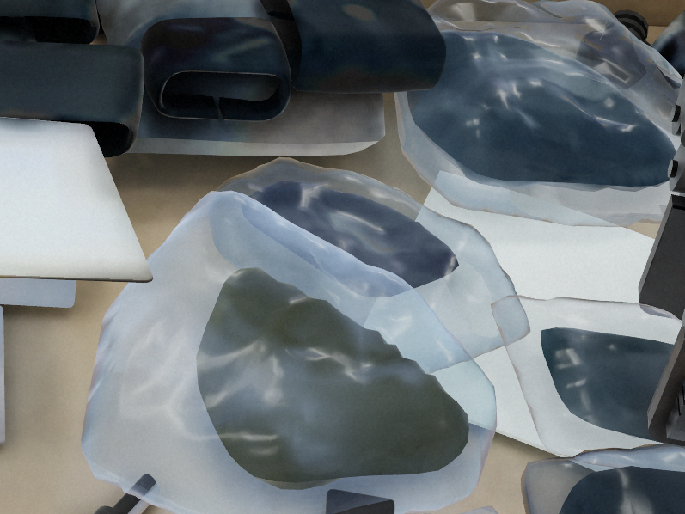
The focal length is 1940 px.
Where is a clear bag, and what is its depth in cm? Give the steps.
Position in the image: (229, 426)
Edge pixels: (110, 306), (474, 488)
Span in the image = √((474 - 110)² + (488 - 306)²) = 407 px
Physical span ≈ 10.7 cm
Distance = focal length · physical span / span in the image = 1940 · 10.7 / 407 = 51.0 cm
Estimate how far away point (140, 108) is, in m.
0.538
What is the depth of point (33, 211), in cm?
47.4
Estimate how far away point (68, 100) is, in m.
0.528
